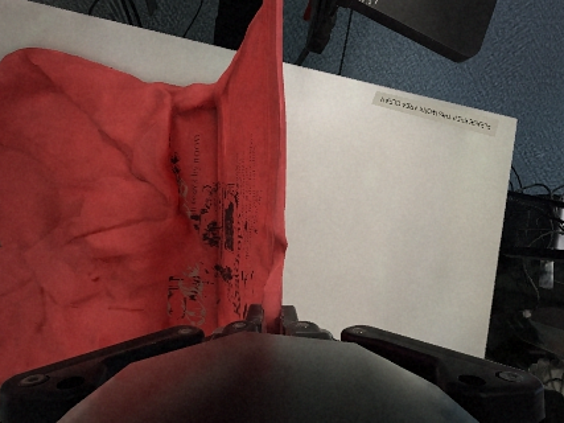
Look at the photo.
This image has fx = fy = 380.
How far back from the lens is the point at (424,65) (cm)?
131.5

What's the z-distance of the point at (156,234) from the camera (cm)?
41.8

Tell me how far into the scene the point at (481,32) sits, measured from the camera. In cm, please.
46.5

how far is the point at (424,65) from the point at (386,230) in real life
In cm, please.
104.4

What's the z-distance of the point at (461,253) from the camera (cm)?
50.5

Range to the point at (311,279) (cm)?
46.4

Quick one: depth of the point at (340,210) (cm)?
47.3

Depth to the point at (386,230), please. In cm, please.
48.4

